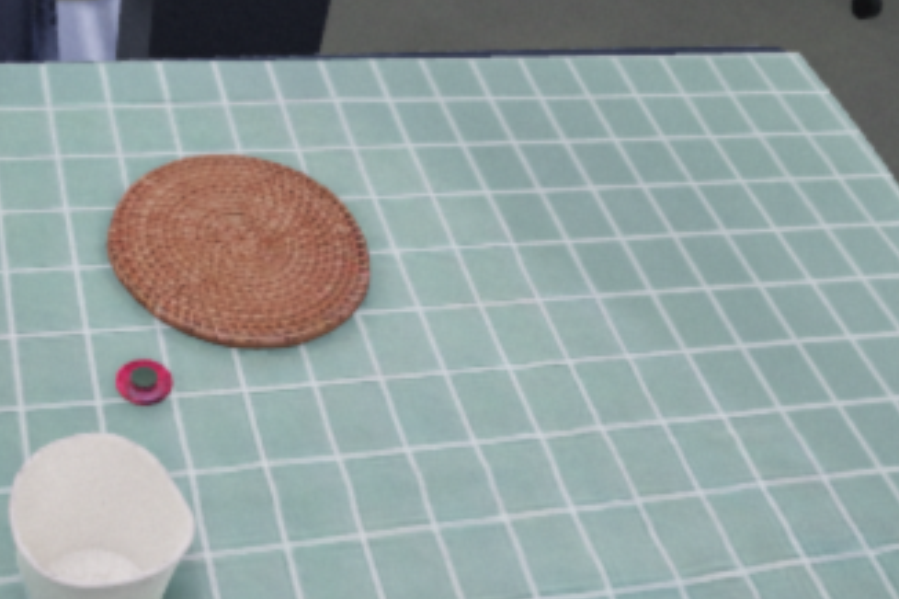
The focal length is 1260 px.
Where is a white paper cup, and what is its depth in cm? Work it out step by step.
Location: (89, 575)
Endpoints: (19, 569), (192, 518)
Span in pixels = sqrt((192 - 19)^2 + (569 - 518)^2) = 180 px
Actual span: about 7.3 cm
Distance = focal length * actual span / span in pixels = 1260 * 7.3 / 180 = 51.1 cm
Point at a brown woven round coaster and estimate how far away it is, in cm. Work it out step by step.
Location: (194, 238)
Endpoints: (107, 252), (369, 252)
Span in pixels = 369 - 107 = 262 px
Actual span: about 15.2 cm
Distance = focal length * actual span / span in pixels = 1260 * 15.2 / 262 = 73.1 cm
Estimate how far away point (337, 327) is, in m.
0.702
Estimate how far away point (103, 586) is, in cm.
48.5
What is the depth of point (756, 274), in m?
0.794
